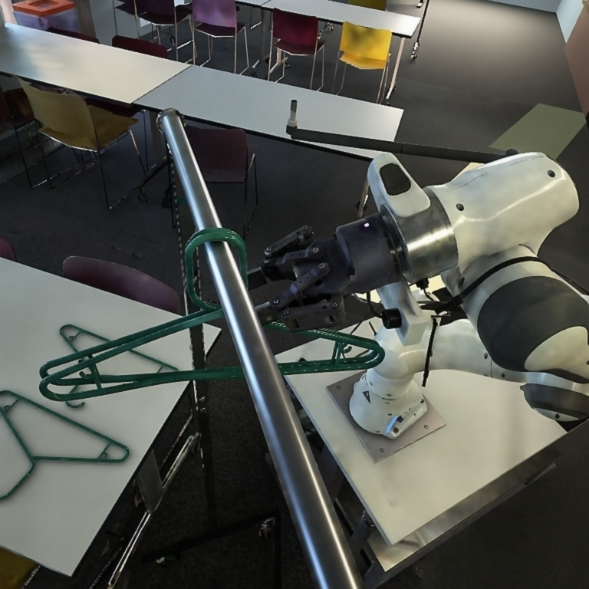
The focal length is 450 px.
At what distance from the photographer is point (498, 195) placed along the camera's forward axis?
0.419 metres

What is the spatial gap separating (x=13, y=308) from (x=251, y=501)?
1.128 m

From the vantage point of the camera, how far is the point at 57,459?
1119 mm

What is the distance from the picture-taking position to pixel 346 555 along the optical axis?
0.808 ft

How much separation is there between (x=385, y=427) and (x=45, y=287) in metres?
1.190

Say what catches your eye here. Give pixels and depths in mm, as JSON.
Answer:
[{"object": "green hanger", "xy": [206, 376], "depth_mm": 576}, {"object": "clothes rack", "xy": [255, 360], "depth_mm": 332}]

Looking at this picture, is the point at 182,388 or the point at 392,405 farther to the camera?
the point at 182,388

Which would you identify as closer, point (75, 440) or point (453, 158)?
point (75, 440)

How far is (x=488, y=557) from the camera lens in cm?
174.9

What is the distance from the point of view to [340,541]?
0.251 m

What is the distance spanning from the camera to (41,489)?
107.2cm

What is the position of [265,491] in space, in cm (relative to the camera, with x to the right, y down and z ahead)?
(-11.7, 80.2, 184.4)

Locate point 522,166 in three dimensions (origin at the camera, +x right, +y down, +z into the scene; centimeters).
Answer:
(21.4, -12.1, 42.7)

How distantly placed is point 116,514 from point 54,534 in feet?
2.616

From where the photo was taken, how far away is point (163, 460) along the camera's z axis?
1.885 meters

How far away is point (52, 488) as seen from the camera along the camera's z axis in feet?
3.530

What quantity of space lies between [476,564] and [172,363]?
138.8 centimetres

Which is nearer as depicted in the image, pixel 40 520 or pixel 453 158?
pixel 40 520
